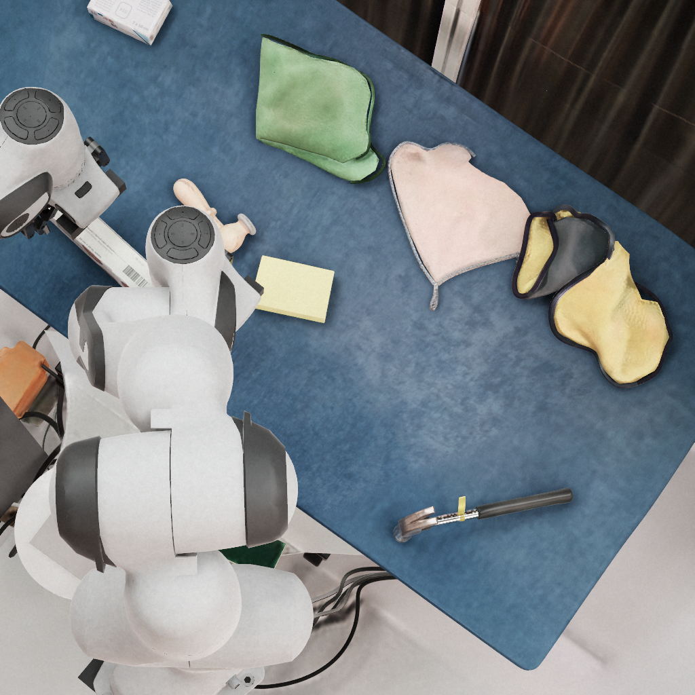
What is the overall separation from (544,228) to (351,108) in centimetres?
30.6

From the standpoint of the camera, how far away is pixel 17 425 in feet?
8.196

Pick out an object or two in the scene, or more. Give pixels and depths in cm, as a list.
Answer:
- yellow sponge [296, 285]: 221.2 cm
- pink cloth [430, 195]: 224.6 cm
- green cloth [305, 95]: 227.1 cm

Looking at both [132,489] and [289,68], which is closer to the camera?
[132,489]

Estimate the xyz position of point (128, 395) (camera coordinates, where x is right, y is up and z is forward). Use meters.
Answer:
(-0.197, -0.043, 1.517)

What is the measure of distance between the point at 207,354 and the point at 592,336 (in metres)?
0.831

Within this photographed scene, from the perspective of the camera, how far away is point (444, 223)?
225.3cm

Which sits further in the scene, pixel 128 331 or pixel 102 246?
pixel 102 246

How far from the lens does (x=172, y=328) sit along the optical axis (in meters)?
1.560

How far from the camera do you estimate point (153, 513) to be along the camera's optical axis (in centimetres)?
145.3

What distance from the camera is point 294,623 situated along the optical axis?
1.752m

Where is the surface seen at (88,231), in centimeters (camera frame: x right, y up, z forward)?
(-33.8, 15.2, 219.8)

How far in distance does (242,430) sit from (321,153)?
0.837 metres

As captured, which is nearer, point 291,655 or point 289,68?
point 291,655

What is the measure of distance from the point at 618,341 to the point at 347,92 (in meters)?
0.496

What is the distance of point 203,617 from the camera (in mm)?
1506

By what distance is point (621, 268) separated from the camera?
2.191m

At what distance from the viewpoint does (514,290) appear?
7.352 feet
